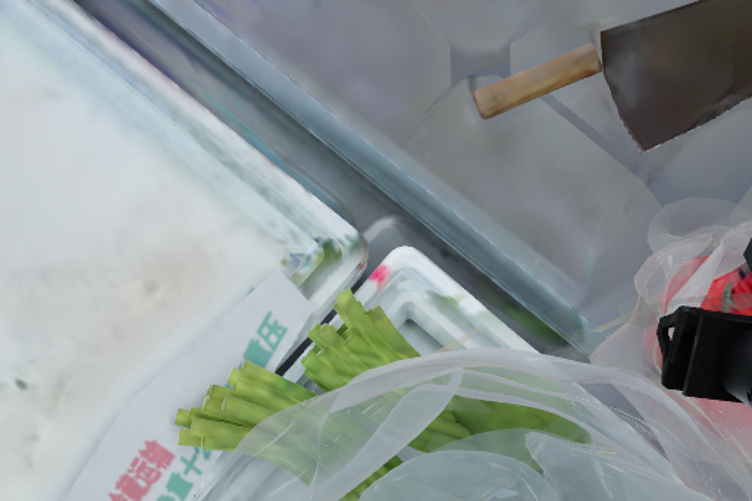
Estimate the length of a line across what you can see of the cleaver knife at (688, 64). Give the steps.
True span ≈ 10.8 cm
Edge pixels: (663, 11), (713, 118)
Apparent span = √((713 − 663)² + (118 − 11)²) = 118 px
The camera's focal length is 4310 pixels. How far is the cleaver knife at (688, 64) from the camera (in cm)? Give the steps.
Depth = focal length × true span / apparent span = 4310 × 10.8 / 118 = 394.5 cm
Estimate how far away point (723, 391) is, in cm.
339.8
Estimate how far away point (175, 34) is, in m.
3.806
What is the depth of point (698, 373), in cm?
338.5
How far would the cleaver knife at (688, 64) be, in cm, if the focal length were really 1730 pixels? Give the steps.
Depth = focal length × true span / apparent span = 1730 × 10.8 / 118 = 158.3 cm
